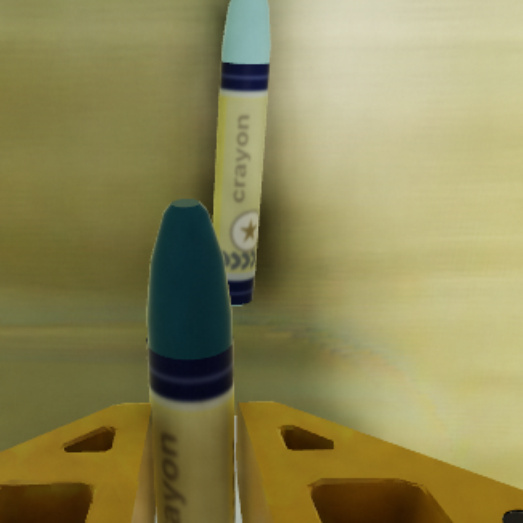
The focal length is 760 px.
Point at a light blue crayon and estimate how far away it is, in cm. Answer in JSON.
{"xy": [249, 76], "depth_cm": 15.6}
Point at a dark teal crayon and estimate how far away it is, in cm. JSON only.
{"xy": [183, 485], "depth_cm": 9.2}
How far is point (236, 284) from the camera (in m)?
0.172
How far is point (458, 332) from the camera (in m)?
0.186
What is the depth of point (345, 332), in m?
0.187
